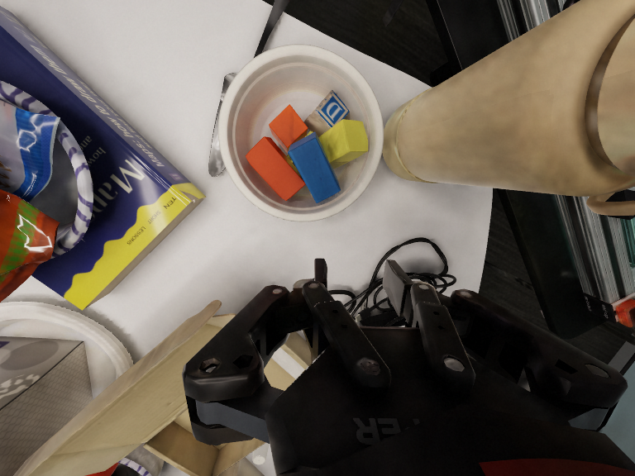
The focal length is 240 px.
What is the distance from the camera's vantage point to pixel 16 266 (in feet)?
0.646

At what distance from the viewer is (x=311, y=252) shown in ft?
1.064

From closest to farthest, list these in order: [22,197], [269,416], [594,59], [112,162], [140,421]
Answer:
[269,416], [594,59], [22,197], [112,162], [140,421]

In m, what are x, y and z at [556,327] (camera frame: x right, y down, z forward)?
(0.387, 0.146, 0.388)

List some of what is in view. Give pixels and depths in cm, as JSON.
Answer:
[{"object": "plain blue block", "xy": [325, 185], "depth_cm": 24.4}, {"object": "orange block", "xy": [285, 127], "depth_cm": 24.1}, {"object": "yellow block", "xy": [339, 144], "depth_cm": 22.9}]

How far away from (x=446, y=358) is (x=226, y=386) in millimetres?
67

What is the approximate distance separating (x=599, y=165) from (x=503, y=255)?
140.6 cm

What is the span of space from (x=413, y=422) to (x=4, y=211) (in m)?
0.307

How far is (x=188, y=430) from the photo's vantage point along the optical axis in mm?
392

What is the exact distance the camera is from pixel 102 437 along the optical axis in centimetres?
28.4

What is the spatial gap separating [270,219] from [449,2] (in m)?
0.304

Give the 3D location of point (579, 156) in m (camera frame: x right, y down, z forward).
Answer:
(0.114, -0.035, 0.104)

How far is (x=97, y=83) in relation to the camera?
25.3cm

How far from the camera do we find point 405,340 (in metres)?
0.091

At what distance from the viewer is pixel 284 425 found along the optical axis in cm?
6.0

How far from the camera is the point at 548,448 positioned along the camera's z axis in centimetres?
3.5

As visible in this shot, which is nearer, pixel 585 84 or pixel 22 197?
pixel 585 84

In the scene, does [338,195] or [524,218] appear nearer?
[338,195]
